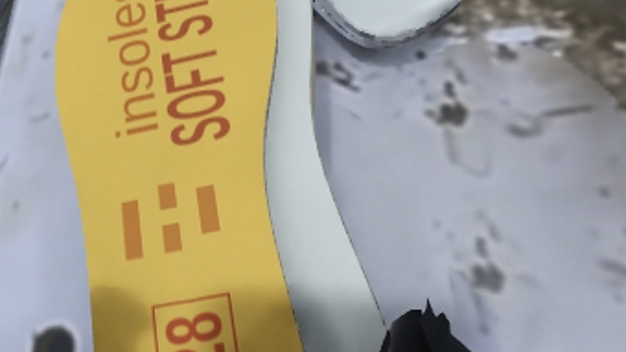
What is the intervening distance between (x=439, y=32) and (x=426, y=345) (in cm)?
16.2

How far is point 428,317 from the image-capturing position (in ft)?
0.297

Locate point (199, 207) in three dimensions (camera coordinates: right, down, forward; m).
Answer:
(-0.033, 0.009, 0.125)

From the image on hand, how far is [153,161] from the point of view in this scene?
130mm

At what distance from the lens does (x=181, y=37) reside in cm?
14.6

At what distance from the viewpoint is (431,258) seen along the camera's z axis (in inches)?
7.13

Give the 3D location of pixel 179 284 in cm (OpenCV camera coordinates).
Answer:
(-3.7, 3.0, 11.7)

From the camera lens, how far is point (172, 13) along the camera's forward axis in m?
0.149

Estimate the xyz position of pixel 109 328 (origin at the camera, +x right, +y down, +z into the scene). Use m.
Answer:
(-0.055, 0.041, 0.112)

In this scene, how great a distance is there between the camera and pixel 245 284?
0.118 meters

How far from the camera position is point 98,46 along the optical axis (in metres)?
0.144

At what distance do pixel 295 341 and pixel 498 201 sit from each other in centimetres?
11.1

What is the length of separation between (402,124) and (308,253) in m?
0.094

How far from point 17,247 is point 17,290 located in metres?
0.019

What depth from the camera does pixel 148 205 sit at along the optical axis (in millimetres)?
125

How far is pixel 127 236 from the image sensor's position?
0.122 meters

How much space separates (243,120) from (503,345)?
0.397ft

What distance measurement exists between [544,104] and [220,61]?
0.135m
